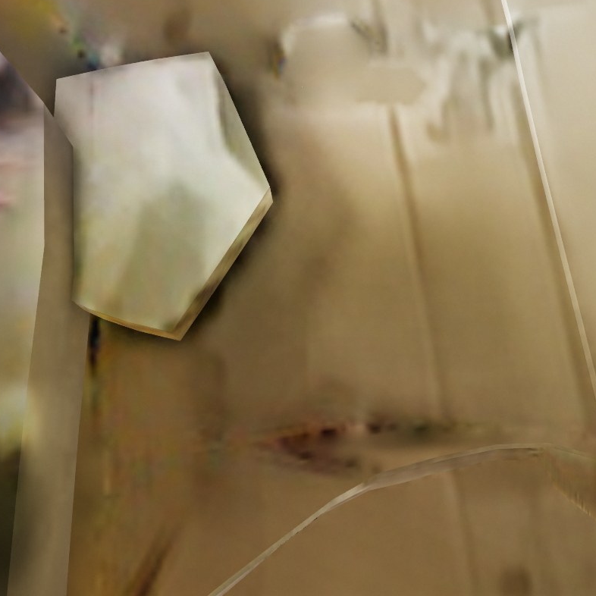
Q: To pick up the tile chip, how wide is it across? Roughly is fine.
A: 4 centimetres
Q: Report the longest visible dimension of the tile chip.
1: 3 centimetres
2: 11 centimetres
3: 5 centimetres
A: 3: 5 centimetres
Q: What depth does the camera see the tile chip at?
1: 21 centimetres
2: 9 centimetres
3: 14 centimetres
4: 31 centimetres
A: 3: 14 centimetres
